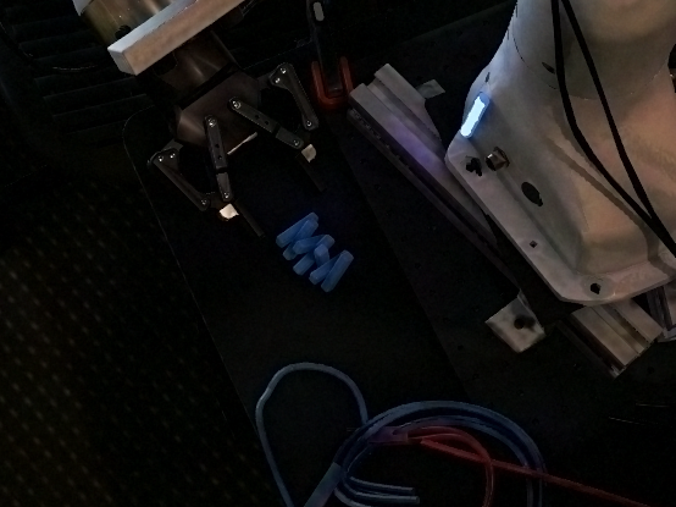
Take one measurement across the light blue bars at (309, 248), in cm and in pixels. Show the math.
Real span ≈ 5.8 cm
Edge pixels: (291, 227), (338, 280)
Apparent span = √((338 − 291)² + (280 − 227)²) = 71 px
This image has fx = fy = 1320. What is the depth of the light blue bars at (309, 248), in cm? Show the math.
Distance = focal length × real span / apparent span = 1320 × 5.8 / 71 = 107.8 cm
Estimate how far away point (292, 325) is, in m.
1.058
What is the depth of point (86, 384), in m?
1.760
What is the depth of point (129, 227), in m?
1.826
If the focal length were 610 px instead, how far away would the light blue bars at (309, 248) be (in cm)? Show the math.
Distance = focal length × real span / apparent span = 610 × 5.8 / 71 = 49.8 cm
